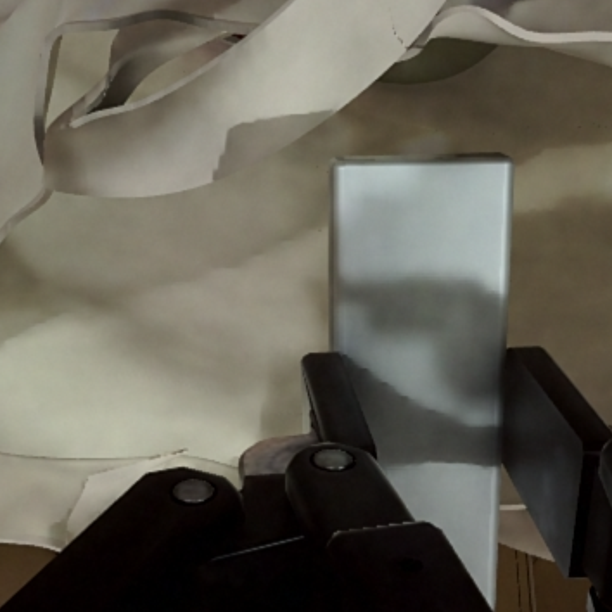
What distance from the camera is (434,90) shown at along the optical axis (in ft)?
1.831

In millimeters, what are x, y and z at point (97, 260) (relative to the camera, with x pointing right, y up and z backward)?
(-79, 17, -360)

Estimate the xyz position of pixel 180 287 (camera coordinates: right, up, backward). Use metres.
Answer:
(-0.048, 0.007, -0.366)

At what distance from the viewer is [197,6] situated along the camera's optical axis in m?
0.195

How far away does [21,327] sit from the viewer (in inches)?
12.51

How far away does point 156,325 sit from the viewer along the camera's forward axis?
34.1 centimetres

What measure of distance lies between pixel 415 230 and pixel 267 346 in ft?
0.654

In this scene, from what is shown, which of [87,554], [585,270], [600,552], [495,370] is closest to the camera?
[87,554]

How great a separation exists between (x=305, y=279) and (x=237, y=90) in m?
0.217

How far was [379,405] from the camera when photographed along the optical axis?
0.170 meters

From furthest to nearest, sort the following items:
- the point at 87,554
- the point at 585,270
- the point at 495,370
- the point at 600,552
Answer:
the point at 585,270, the point at 495,370, the point at 600,552, the point at 87,554

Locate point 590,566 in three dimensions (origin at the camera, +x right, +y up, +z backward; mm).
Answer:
(39, -36, -139)

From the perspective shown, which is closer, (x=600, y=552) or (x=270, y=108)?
(x=600, y=552)

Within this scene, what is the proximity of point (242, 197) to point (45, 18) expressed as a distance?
19.1 centimetres

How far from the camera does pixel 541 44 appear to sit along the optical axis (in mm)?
202

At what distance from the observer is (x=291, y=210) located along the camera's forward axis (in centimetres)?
42.1

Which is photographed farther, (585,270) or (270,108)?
(585,270)

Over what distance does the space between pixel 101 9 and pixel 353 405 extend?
99 millimetres

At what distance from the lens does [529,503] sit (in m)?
0.161

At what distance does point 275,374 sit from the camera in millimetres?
345

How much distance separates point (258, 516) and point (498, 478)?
0.214 feet
